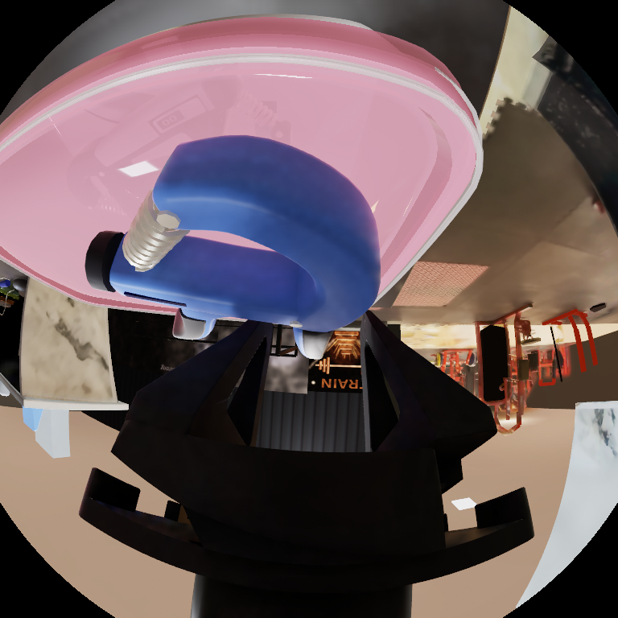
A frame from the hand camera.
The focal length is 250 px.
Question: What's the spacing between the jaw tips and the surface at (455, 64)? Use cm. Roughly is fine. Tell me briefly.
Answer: 16 centimetres away.

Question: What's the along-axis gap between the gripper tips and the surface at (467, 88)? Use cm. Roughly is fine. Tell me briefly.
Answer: Close to 6 centimetres.

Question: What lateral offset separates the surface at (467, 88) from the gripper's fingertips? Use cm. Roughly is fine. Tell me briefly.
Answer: Close to 9 centimetres to the right.

